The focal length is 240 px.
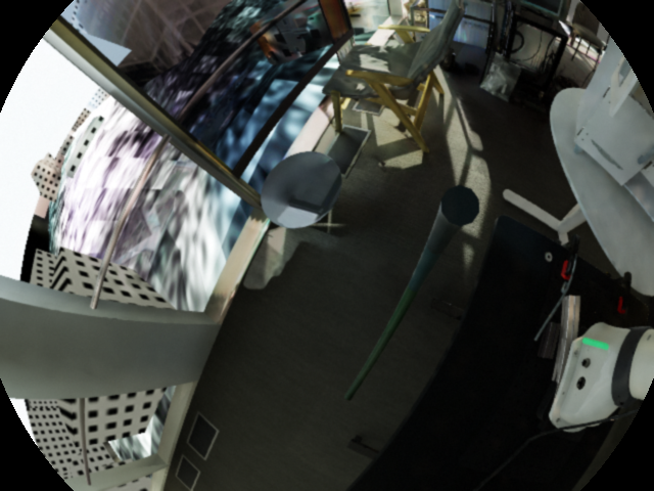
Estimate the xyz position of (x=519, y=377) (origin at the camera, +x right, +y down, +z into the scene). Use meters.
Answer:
(0.362, 0.248, 0.306)

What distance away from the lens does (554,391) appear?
25.3 centimetres

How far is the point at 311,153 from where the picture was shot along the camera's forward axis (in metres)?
1.241

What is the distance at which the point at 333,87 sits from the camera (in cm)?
129.5

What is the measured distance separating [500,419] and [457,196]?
0.528 metres

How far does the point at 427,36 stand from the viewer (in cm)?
103.6

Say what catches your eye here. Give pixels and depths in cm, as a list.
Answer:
- chair (410, 60): 125.7 cm
- side table (299, 201): 117.6 cm

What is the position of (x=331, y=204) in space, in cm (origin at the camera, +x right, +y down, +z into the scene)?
(2.1, -19.3, 112.3)

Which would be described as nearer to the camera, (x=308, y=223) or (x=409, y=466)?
(x=409, y=466)

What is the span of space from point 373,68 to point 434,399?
168.7cm

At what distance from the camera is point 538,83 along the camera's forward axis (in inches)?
45.40

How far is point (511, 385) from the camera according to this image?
30.8 cm

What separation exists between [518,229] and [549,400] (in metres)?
0.355

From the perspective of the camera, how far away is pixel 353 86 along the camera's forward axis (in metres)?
1.247

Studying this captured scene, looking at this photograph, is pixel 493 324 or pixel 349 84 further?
pixel 349 84

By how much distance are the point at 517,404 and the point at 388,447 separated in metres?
0.265

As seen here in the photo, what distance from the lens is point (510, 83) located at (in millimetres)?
1286

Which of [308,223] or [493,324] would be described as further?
[308,223]
